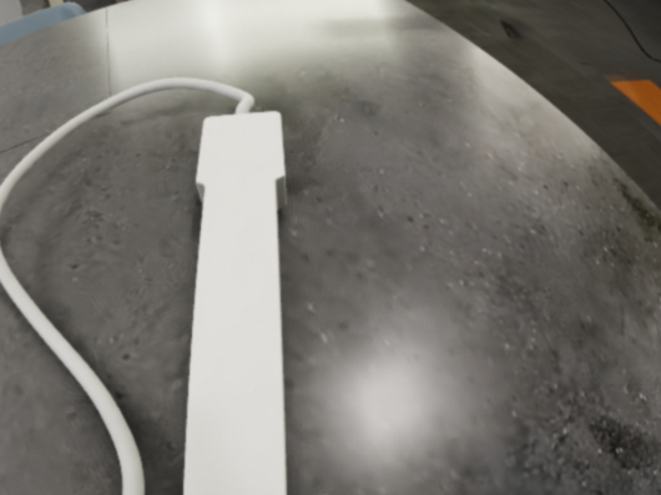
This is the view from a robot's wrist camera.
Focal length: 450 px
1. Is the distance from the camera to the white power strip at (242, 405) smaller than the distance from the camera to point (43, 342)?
Yes
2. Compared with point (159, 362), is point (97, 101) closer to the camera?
No
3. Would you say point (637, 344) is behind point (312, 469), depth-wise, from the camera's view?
Yes
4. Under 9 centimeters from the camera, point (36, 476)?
No
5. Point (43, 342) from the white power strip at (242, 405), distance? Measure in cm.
12.8 centimeters
